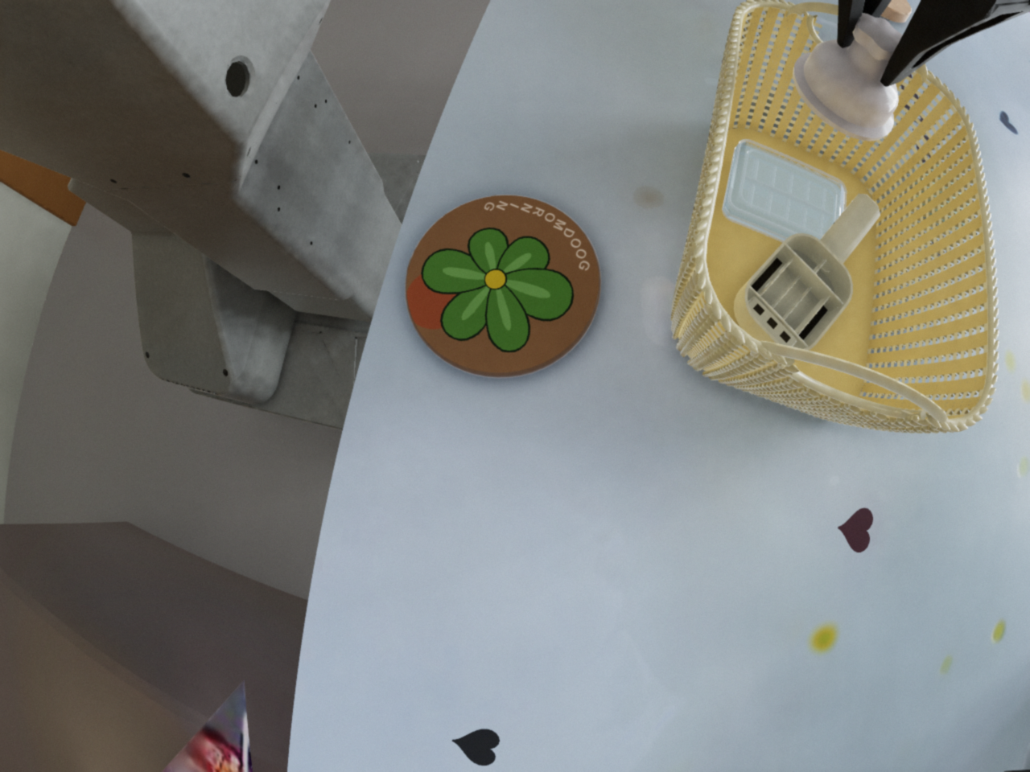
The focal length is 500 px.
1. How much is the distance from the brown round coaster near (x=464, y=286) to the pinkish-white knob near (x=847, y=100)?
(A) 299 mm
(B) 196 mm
(B)
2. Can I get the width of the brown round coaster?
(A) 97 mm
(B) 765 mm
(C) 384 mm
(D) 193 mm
(A)
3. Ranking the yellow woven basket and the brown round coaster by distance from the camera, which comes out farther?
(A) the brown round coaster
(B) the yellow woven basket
(A)
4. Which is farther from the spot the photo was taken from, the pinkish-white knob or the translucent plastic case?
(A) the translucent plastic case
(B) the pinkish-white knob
(A)
